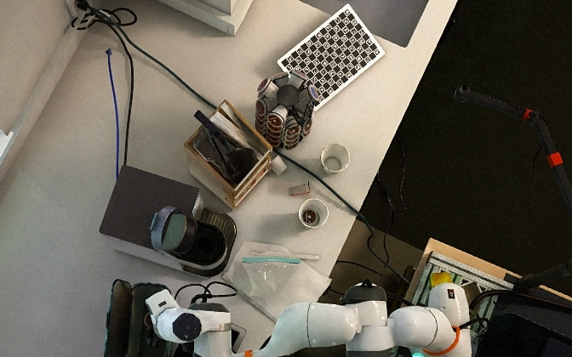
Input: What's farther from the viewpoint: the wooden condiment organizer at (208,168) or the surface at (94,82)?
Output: surface at (94,82)
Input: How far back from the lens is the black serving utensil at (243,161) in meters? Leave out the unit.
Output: 2.68
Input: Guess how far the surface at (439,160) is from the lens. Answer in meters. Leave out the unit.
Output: 3.95
